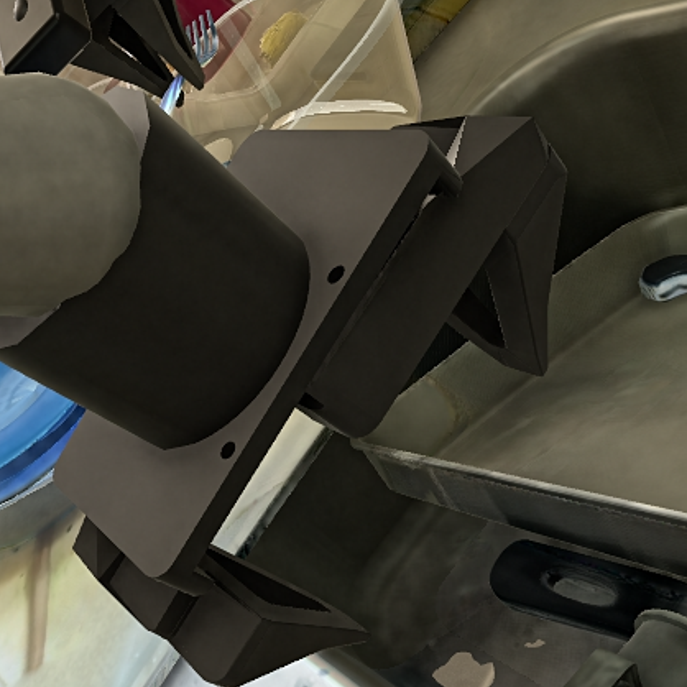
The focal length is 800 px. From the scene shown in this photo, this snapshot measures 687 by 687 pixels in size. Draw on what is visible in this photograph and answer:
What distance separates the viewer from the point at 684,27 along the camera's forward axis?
17.75 inches

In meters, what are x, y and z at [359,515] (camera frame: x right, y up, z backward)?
(0.009, -0.105, -0.492)

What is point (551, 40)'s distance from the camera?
1.616ft

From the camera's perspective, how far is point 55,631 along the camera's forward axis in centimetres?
38.7

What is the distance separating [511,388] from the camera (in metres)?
0.490

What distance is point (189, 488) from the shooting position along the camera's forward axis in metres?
0.162

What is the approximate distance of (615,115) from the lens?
508mm

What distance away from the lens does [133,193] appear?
0.451ft

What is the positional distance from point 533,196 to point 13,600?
37.4 centimetres

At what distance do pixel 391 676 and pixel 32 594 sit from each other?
213mm

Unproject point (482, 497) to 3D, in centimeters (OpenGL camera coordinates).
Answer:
(5.8, -6.8, -36.4)

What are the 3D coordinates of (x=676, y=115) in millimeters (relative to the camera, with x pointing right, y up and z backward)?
(156, 104, -491)

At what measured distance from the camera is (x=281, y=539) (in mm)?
456

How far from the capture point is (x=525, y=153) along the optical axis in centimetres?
18.7
